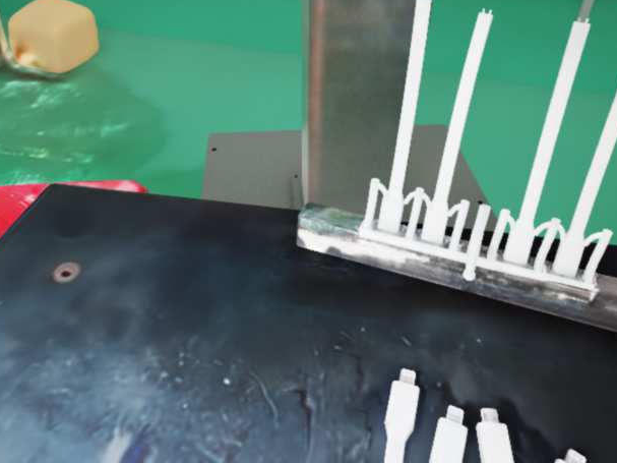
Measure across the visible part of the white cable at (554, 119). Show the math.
True size ≈ 11.2 cm
Opposite edges: (514, 262), (582, 22)
Apparent size = √((582 − 514)² + (262 − 22)²) = 249 px
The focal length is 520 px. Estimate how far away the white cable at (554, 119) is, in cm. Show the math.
Depth = focal length × true size / apparent size = 520 × 11.2 / 249 = 23.4 cm
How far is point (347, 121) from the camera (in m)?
0.707
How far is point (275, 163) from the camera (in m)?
1.009
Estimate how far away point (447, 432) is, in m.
0.195
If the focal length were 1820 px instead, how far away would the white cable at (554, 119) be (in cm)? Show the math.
Depth = focal length × true size / apparent size = 1820 × 11.2 / 249 = 81.9 cm
